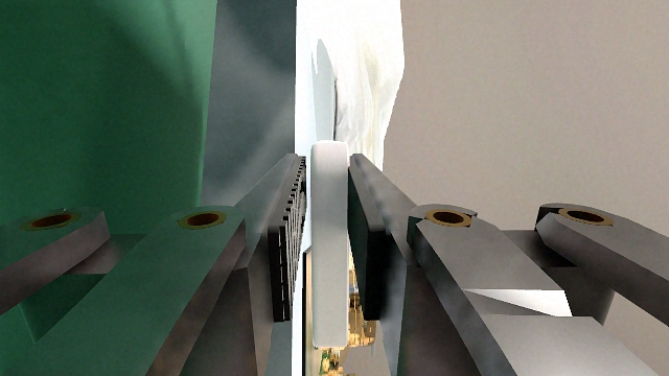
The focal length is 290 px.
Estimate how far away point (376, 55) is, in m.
0.207
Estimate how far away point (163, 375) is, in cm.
1.9
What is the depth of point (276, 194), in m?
0.063
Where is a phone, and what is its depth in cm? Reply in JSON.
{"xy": [337, 249], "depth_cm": 9.5}
